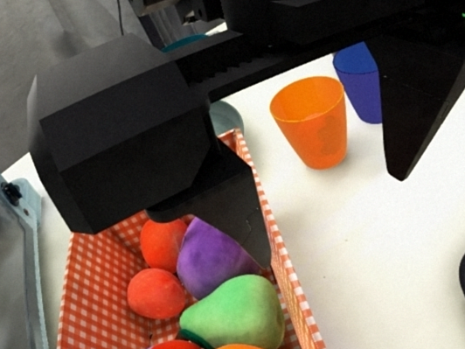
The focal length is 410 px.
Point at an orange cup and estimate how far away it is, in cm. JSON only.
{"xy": [308, 95], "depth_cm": 44.2}
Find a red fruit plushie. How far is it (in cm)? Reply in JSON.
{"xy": [145, 297], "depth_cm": 31.9}
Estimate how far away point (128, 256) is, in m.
0.383
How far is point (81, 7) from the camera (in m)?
1.092
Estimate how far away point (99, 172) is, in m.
0.080
